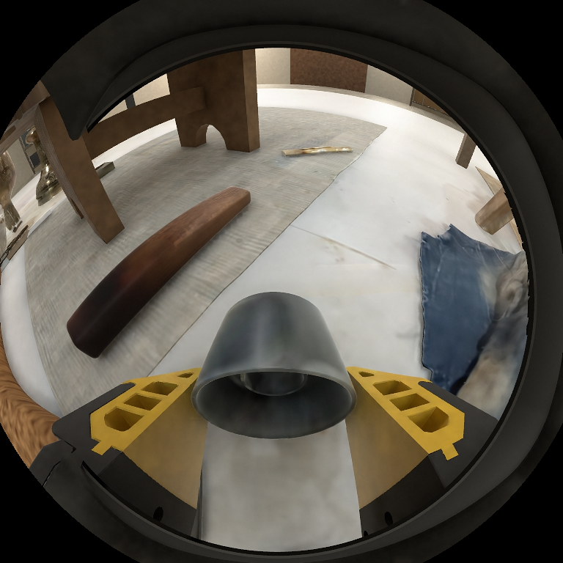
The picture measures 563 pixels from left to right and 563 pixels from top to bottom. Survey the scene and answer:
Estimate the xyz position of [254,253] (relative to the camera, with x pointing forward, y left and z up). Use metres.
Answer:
(0.205, 0.026, 0.027)

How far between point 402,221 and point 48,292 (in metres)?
0.494

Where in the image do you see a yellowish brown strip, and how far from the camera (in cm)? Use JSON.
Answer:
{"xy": [330, 149], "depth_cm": 36.5}

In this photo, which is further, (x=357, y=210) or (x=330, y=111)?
(x=330, y=111)

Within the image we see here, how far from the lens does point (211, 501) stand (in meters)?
0.083

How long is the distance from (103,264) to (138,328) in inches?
4.77

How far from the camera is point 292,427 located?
85 millimetres

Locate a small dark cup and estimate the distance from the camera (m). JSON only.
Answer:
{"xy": [259, 338], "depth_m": 0.063}

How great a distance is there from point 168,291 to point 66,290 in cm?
17.1

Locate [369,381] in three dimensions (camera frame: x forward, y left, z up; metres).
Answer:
(0.069, -0.032, -0.036)

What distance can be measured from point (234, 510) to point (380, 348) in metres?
0.158

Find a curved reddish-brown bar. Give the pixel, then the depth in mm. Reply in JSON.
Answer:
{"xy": [119, 291], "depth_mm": 136}

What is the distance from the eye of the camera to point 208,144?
425 millimetres

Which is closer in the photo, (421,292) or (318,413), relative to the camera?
(318,413)

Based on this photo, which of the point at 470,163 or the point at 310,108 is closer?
the point at 470,163

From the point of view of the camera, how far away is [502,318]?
0.444ft

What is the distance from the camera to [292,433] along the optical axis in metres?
0.082

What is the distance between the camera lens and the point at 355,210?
253 mm

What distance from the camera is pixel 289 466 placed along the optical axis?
10.2cm

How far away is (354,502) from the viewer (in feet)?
0.270
